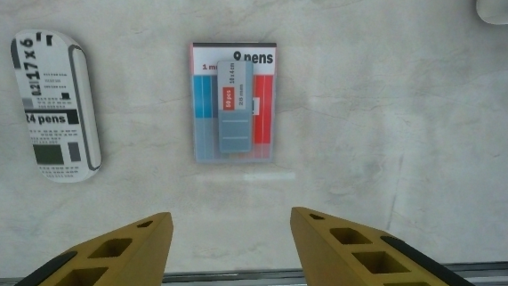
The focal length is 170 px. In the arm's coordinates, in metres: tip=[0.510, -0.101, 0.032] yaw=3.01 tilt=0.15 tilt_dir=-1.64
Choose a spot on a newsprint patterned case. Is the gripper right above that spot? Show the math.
Newsprint patterned case: pixel (60, 68)
Spot straight below the gripper: (230, 152)
Offset right in the picture ≈ -0.168 m
Offset up in the picture ≈ 0.095 m
Picture right, in the arm's axes = (cos(yaw), sin(yaw)) = (cos(3.01), sin(3.01)) = (-0.991, 0.131)
Picture up, in the arm's axes = (-sin(yaw), cos(yaw)) = (-0.131, -0.991)
Move = offset right * picture right + offset up * picture up = -0.168 * (-0.991, 0.131) + 0.095 * (-0.131, -0.991) = (0.154, -0.116) m
Goal = tip + move = (0.510, -0.101) + (0.154, -0.116) = (0.664, -0.217) m
Length of the move = sqrt(0.154^2 + (-0.116)^2) = 0.193 m
Lined up (within 0.02 m)? 0.193 >= 0.02, so no
